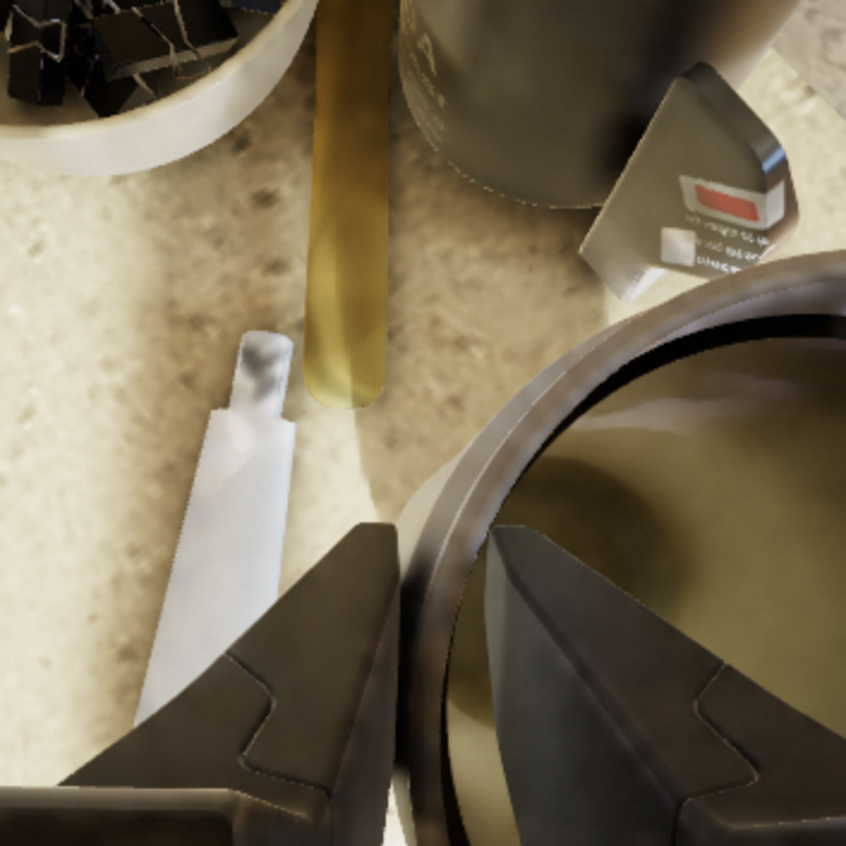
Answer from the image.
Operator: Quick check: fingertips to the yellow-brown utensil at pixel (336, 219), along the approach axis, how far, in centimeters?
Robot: 23.8 centimeters.
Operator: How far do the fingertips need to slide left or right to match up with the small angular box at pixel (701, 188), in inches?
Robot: 2.7 inches to the right.
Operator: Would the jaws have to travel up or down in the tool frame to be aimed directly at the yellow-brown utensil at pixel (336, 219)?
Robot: Down.
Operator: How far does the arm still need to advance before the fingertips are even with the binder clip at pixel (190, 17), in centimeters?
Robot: 24.9 centimeters.
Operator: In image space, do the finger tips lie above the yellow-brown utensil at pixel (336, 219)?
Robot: No.
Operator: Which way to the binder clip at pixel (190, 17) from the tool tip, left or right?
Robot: Left.
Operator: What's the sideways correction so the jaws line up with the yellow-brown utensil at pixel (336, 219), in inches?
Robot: 0.7 inches to the left.
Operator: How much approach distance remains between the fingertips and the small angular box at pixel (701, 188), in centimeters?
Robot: 15.2 centimeters.
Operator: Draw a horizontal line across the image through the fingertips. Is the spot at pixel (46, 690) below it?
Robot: Yes.
